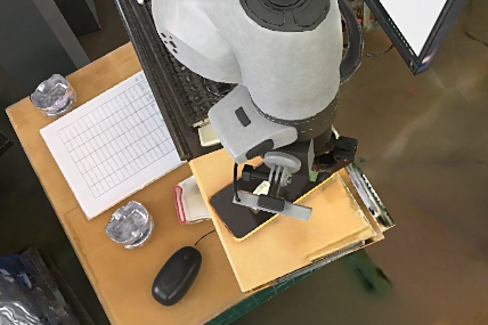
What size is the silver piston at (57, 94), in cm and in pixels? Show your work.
Physical size ≈ 7.9 cm
Edges: (40, 112), (69, 83)
Size in pixels = √((69 − 40)² + (112 − 83)²) = 41 px
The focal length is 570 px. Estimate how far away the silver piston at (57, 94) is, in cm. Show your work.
Depth = focal length × physical size / size in pixels = 570 × 7.9 / 41 = 109.8 cm
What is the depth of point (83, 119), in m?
1.097
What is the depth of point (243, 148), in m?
0.553
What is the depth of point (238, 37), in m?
0.449
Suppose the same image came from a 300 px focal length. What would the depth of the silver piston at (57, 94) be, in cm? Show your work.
Depth = focal length × physical size / size in pixels = 300 × 7.9 / 41 = 57.8 cm
